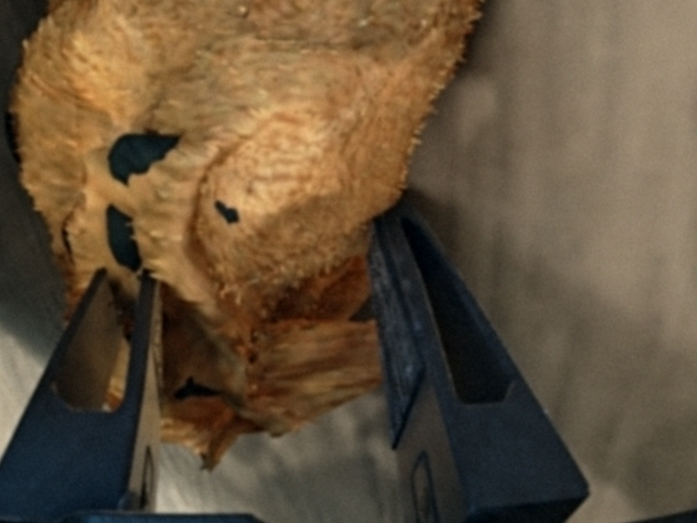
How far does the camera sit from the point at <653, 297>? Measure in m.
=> It's roughly 0.114 m from the lens.
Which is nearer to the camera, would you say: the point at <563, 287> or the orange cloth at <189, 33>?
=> The orange cloth at <189, 33> is nearer.
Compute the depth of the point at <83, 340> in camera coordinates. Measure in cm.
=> The point at <83, 340> sits about 8.7 cm away.
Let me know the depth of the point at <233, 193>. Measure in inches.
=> 3.6 in.
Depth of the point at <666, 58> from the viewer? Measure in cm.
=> About 9.2 cm.
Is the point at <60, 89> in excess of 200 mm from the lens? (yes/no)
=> no
